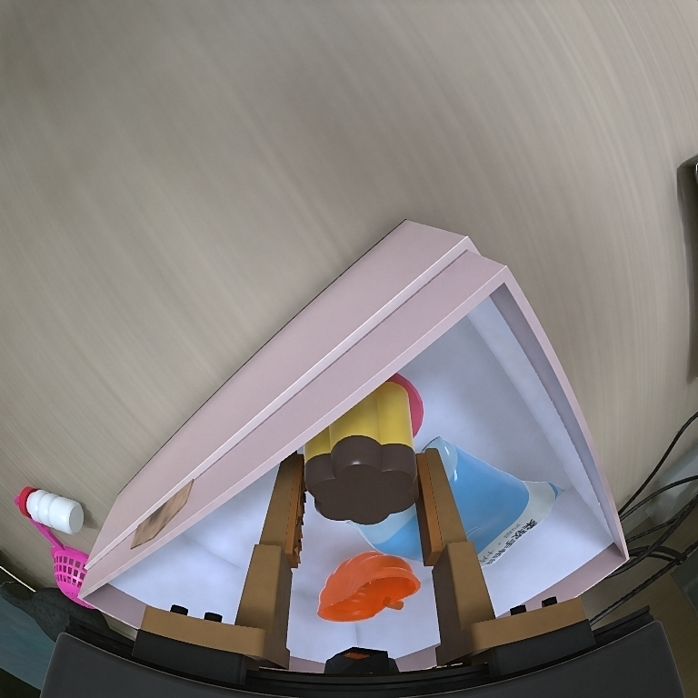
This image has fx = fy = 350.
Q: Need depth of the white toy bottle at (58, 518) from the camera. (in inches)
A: About 5.4 inches
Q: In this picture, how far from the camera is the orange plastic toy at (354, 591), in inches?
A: About 6.0 inches
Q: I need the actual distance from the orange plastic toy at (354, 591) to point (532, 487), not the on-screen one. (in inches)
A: About 4.2 inches
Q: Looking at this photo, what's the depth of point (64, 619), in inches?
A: About 6.6 inches
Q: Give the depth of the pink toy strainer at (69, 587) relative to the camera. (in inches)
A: About 6.3 inches
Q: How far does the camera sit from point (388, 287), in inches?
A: About 3.0 inches
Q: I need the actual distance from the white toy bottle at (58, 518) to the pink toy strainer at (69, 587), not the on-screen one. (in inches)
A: About 3.9 inches
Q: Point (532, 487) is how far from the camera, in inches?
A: About 6.1 inches
